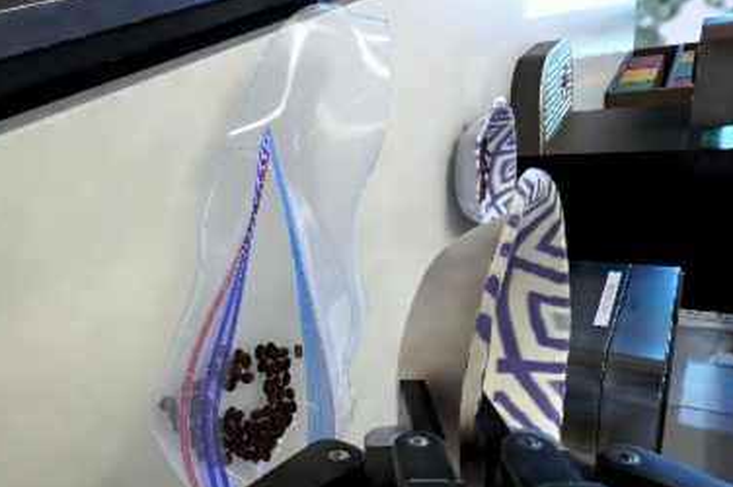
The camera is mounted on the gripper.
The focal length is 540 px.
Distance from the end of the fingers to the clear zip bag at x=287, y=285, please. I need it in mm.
It measures 201 mm.
